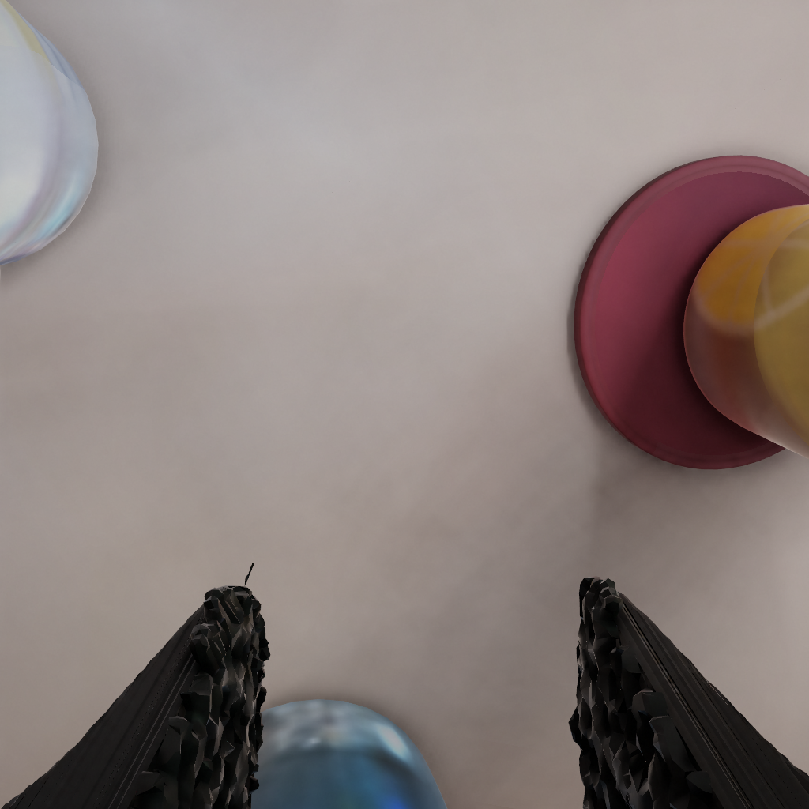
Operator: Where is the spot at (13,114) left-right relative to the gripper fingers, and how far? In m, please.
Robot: Just about 0.064 m left.
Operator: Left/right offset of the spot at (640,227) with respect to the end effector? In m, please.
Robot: 0.063 m right, more or less.
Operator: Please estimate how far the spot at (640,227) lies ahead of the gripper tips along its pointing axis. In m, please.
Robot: Approximately 0.167 m.
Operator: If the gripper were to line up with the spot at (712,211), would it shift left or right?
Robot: Right, no doubt.
